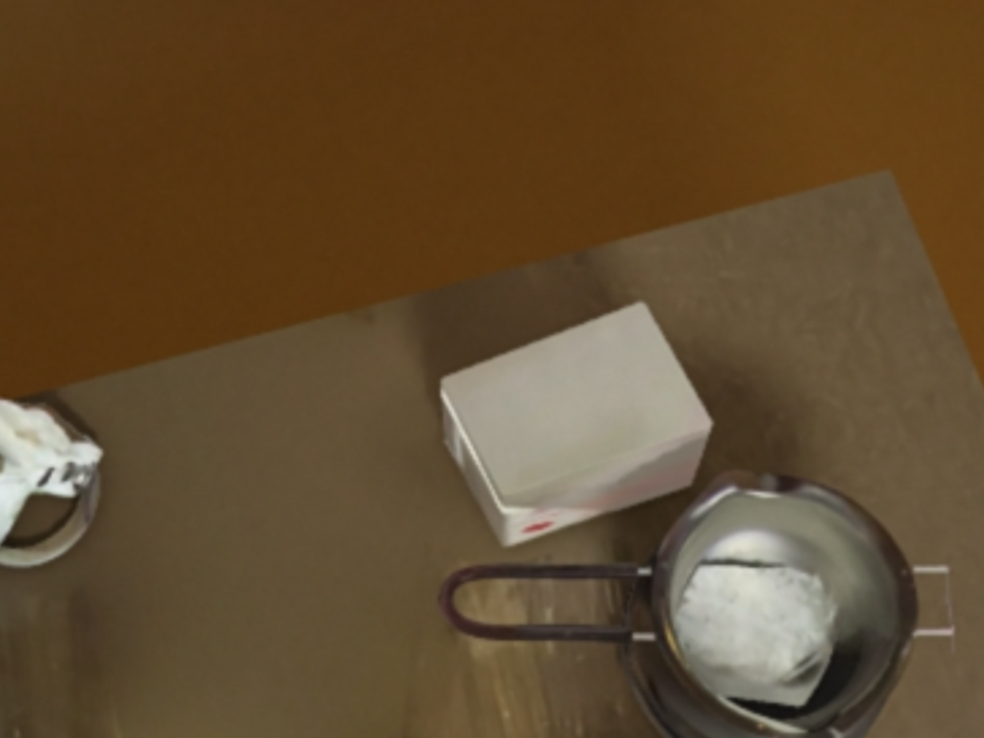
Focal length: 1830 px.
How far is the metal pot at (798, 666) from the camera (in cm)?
100.3
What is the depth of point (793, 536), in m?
1.051
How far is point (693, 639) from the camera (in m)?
1.023
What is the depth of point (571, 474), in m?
1.048
